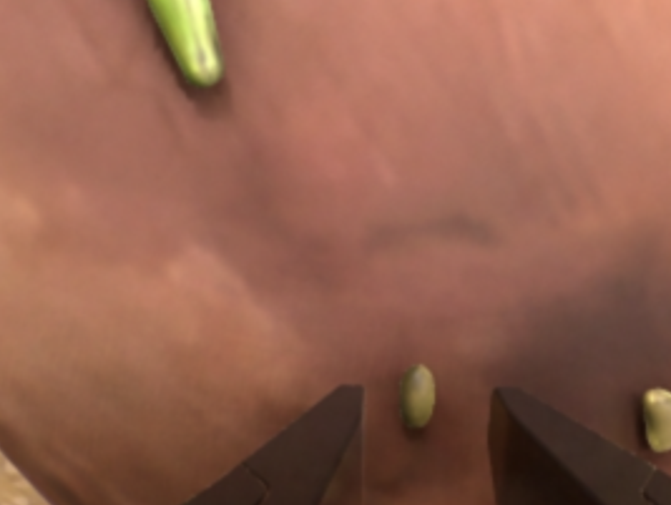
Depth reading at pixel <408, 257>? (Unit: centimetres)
The depth is 11.8 cm.
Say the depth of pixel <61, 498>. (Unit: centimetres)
Depth: 12.5 cm.
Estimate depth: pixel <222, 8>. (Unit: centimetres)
About 11.8 cm from the camera.
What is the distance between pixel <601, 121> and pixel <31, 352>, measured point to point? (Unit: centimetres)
I'd say 10.4 cm.
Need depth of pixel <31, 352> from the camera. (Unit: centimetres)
Somewhere near 12.4 cm.
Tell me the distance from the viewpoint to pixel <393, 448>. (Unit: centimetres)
Pixel <393, 448> sits about 12.1 cm away.
